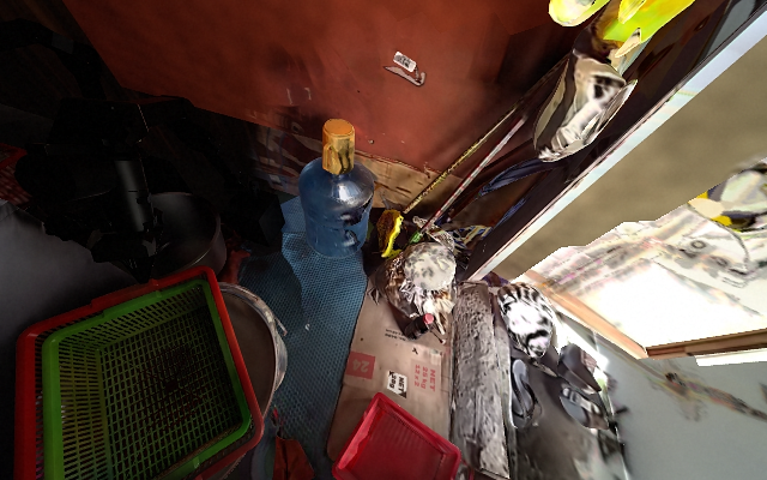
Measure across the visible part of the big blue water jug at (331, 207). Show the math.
True size ≈ 23.7 cm
Endpoints: (302, 207), (371, 207)
Apparent size = 371 − 302 = 69 px
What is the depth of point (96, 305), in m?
0.419
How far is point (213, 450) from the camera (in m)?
0.368
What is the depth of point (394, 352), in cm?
89.4
